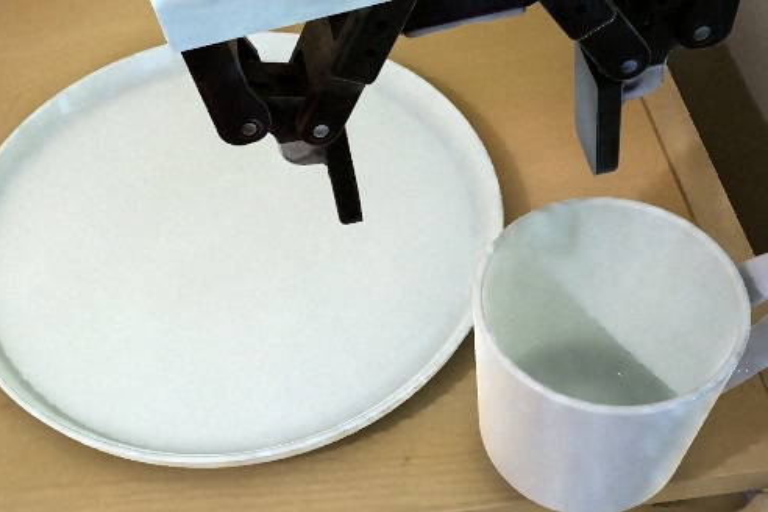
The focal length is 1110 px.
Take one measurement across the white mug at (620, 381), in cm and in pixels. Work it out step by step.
Actual size ≈ 11.8 cm
Edge pixels: (620, 198), (620, 511)
Size in pixels = 511 - 198 = 313 px
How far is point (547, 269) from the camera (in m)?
0.437
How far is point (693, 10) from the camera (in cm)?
27.2
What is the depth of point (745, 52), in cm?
72.4
